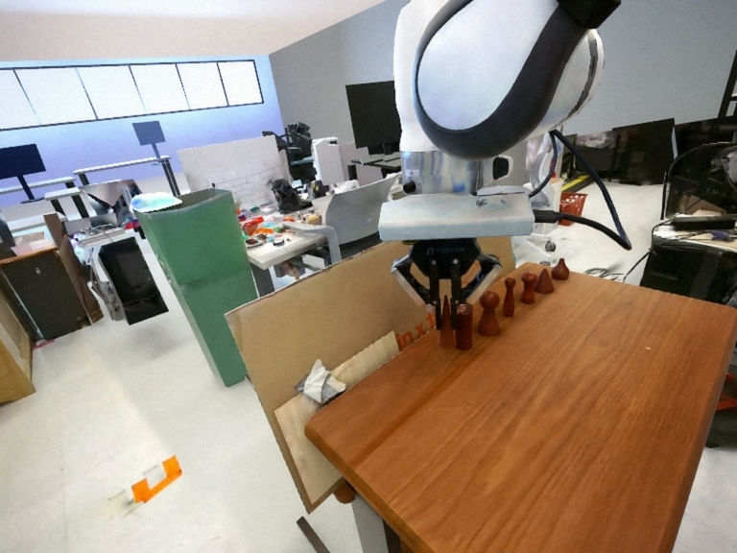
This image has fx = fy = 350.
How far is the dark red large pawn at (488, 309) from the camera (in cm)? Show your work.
Physical size ≈ 7.7 cm
Edge pixels: (488, 289), (488, 336)
Size in the image = 336 - 289 = 47 px
Distance from the camera = focal length × physical size / size in the image = 350 × 7.7 / 47 = 57.3 cm
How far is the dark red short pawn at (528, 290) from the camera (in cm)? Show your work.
Physical size ≈ 6.0 cm
Edge pixels: (528, 304), (529, 271)
Size in the image = √((529 - 528)² + (304 - 271)²) = 33 px
Distance from the camera = focal length × physical size / size in the image = 350 × 6.0 / 33 = 63.6 cm
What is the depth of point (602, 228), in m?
0.301
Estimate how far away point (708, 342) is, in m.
0.488
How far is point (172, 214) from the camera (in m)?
1.220
